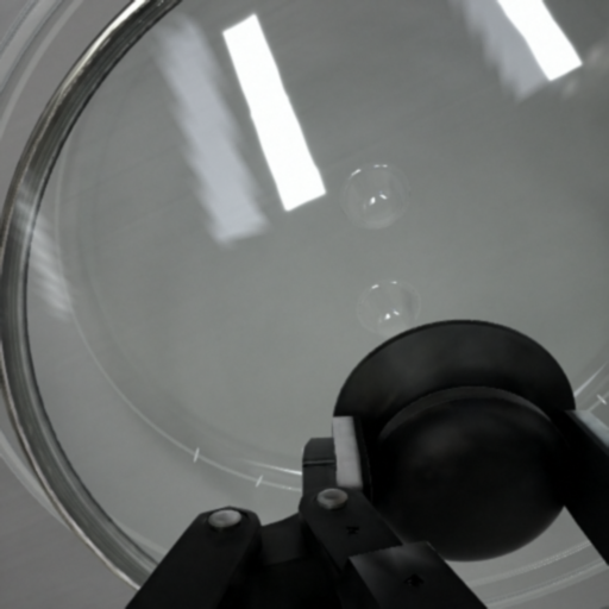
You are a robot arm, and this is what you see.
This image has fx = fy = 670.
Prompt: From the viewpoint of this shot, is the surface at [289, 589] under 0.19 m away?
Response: Yes.

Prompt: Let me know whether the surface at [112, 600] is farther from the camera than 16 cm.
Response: Yes.

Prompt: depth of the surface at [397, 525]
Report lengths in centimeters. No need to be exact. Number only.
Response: 15

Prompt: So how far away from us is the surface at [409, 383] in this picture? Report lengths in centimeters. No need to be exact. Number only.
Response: 15

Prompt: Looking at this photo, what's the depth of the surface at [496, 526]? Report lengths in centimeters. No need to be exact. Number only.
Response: 14

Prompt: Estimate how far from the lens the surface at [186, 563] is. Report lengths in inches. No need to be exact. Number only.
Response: 4

